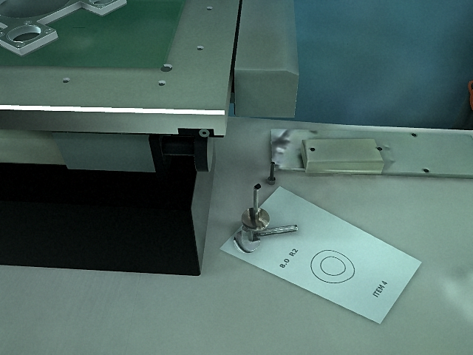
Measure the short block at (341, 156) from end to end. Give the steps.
Physical size ~ 11.0 cm
Edge pixels: (302, 156), (381, 156)
Size in pixels = 381 - 302 = 79 px
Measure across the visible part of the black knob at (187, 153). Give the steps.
Physical size ~ 4.9 cm
Edge pixels: (162, 153), (212, 153)
Size in pixels = 212 - 162 = 50 px
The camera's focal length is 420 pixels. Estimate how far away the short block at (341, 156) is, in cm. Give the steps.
Depth = focal length * physical size / size in pixels = 420 * 11.0 / 79 = 58.5 cm
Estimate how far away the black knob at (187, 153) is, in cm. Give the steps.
Depth = focal length * physical size / size in pixels = 420 * 4.9 / 50 = 41.2 cm
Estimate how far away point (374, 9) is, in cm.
107.2
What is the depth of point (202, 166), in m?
0.385
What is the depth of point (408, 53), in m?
1.163
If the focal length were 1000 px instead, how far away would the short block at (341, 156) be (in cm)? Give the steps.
Depth = focal length * physical size / size in pixels = 1000 * 11.0 / 79 = 139.2 cm
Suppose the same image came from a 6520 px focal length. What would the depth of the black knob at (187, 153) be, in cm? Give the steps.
Depth = focal length * physical size / size in pixels = 6520 * 4.9 / 50 = 639.0 cm
